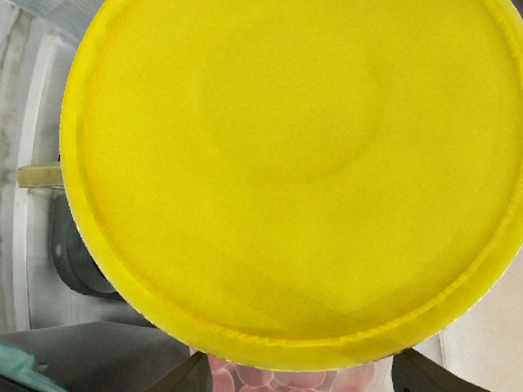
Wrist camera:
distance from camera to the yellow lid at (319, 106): 99 millimetres
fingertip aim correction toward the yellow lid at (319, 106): right 6 millimetres, up 77 millimetres
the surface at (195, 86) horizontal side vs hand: left
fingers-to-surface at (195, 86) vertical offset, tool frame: up 84 millimetres
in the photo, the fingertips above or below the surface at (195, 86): below
